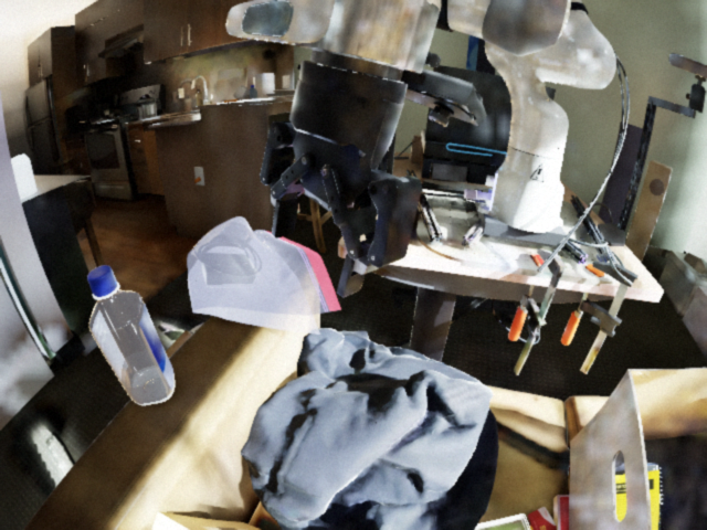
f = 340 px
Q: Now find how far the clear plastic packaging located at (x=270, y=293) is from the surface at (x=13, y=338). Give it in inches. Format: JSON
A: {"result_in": 53.5}
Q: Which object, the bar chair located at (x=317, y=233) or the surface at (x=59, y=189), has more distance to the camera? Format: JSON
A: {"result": "bar chair located at (x=317, y=233)"}
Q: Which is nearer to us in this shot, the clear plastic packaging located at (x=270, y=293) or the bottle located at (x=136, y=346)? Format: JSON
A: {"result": "bottle"}
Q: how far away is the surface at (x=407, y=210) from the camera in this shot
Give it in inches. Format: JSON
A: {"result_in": 8.4}
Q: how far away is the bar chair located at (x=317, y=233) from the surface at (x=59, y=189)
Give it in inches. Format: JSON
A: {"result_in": 57.5}
